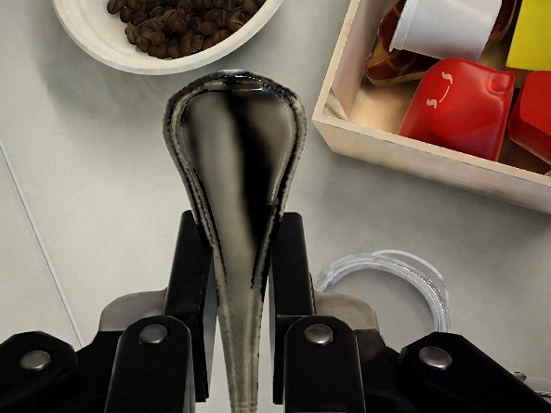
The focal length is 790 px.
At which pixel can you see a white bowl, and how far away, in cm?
[69,2], 45.9 cm

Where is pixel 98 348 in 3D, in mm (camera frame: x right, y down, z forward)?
(-30, 24, 135)

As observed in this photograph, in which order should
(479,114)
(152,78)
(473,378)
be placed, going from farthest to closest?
(152,78) → (479,114) → (473,378)

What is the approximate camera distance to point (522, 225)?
0.423 m

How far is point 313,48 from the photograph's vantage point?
470 mm

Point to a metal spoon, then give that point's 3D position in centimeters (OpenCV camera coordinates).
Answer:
(252, 172), at (-0.4, -0.6, 14.3)

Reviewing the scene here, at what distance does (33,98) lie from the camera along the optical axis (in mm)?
510

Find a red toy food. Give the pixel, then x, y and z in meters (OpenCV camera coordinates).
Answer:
(546, 96), at (0.132, -0.054, 0.390)

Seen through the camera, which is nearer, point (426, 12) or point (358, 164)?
point (426, 12)

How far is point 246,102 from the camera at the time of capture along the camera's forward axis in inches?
5.11

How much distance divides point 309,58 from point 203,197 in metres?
0.336

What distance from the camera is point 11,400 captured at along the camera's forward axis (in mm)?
117

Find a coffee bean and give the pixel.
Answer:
(140, 0)

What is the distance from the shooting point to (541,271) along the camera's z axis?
0.417 meters

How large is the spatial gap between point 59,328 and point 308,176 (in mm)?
169

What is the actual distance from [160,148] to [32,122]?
0.091 metres

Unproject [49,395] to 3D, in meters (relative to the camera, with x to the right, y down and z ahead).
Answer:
(-0.035, 0.029, 0.121)

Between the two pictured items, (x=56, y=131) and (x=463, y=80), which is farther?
(x=56, y=131)

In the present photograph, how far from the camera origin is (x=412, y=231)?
43.6 centimetres

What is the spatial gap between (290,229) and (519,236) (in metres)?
0.290

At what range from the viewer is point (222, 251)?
15.8cm
